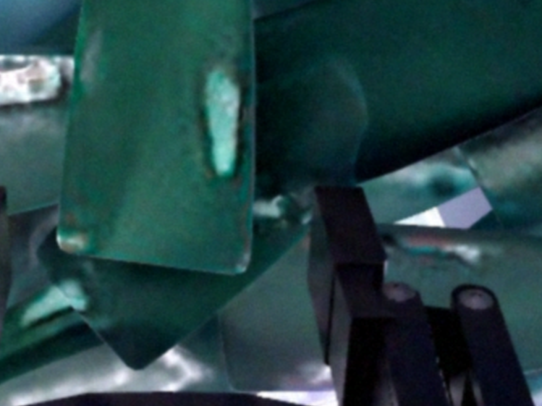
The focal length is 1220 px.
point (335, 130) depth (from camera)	9.2 inches
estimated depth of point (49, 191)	9.1 inches
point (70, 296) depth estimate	10.0 inches
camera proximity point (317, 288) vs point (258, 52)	point (317, 288)
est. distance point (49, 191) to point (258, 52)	1.9 inches
